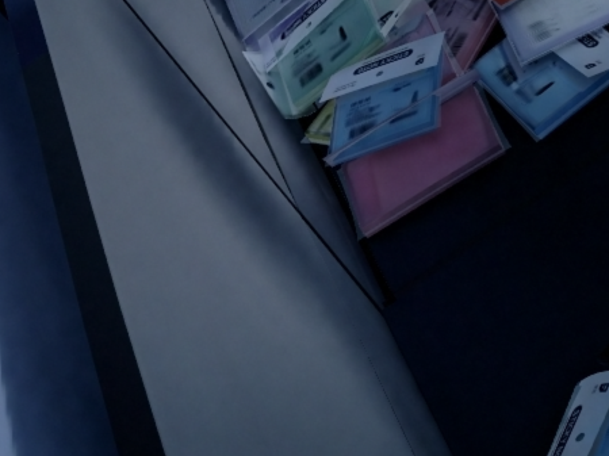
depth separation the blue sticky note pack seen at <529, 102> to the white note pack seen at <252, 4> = 0.8 feet
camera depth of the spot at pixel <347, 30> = 4.3 feet
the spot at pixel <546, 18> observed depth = 4.1 feet
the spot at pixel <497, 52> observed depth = 4.1 feet
